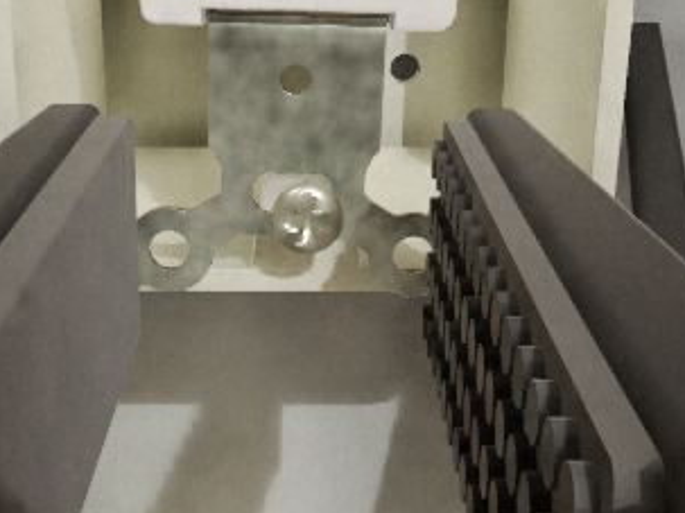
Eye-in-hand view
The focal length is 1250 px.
How far does the silver screw at (301, 222) lie from the point of view of this shot?
About 4.6 in
Please estimate how far the spot at (640, 77) lies ahead of the gripper tips along its pointing axis.
About 1.2 in
With respect to the gripper, is the spot at (640, 77) located on the left or on the right?
Right
